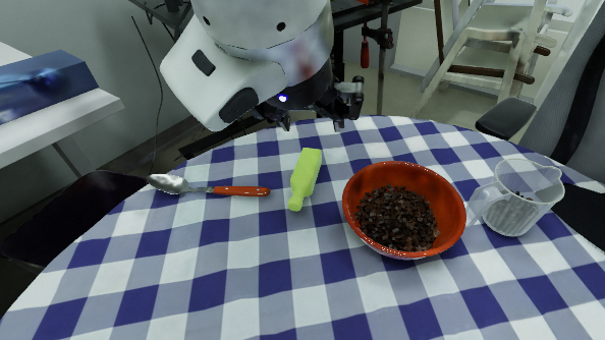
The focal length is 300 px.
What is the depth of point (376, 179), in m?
0.47
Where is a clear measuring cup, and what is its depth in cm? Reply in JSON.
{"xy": [519, 174], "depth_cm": 43.8}
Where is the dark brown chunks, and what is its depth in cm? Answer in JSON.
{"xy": [409, 234], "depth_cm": 41.6}
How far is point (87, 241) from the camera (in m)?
0.42
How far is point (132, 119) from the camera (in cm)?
150.0
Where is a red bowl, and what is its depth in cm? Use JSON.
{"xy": [452, 225], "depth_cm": 40.1}
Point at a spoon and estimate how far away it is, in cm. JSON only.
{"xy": [173, 187], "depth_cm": 49.0}
